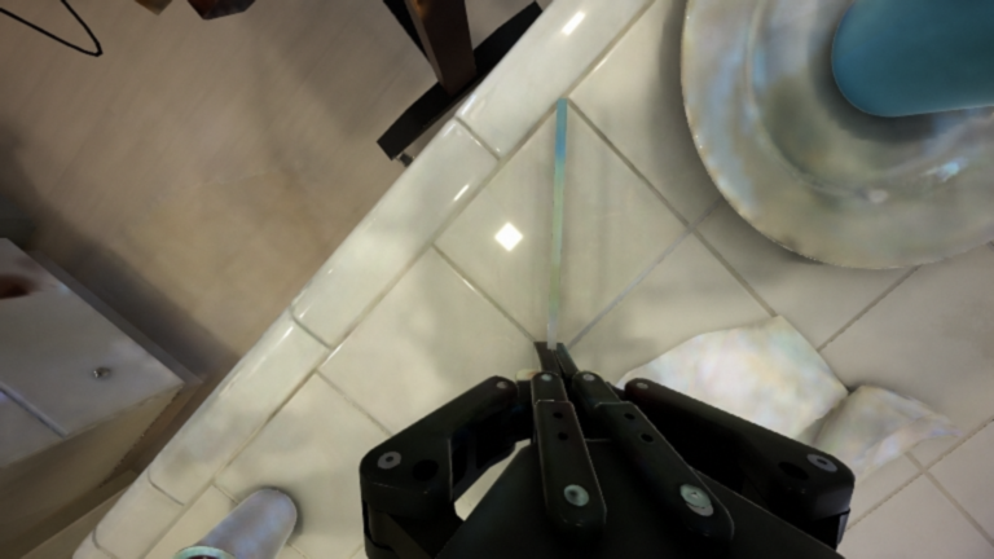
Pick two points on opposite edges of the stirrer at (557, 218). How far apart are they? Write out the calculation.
Real span ≈ 12.0 cm
Endpoints: (552, 350), (562, 98)
Apparent span = √((562 - 552)² + (350 - 98)²) = 252 px
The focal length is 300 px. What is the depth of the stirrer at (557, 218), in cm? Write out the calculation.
Distance from the camera = focal length · real span / apparent span = 300 · 12.0 / 252 = 14.3 cm
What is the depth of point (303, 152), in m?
1.071
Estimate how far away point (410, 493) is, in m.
0.069
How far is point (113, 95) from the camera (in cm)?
105.7
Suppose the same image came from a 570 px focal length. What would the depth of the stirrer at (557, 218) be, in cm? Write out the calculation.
Distance from the camera = focal length · real span / apparent span = 570 · 12.0 / 252 = 27.1 cm
